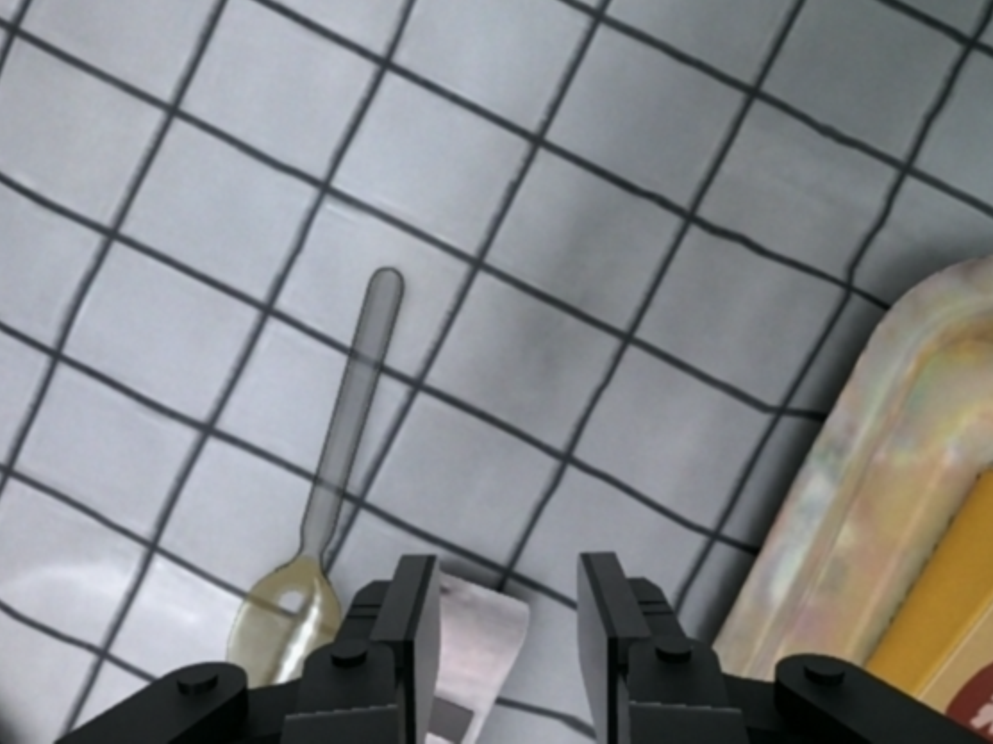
closer_to_gripper the spot at pixel (522, 8) or the spot at pixel (740, 411)	spot at pixel (740, 411)
wrist image vertical delta from the gripper's centerline to the translucent spoon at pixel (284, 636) (millimeters; positive means up)	-43
the translucent spoon horizontal side vs hand	left
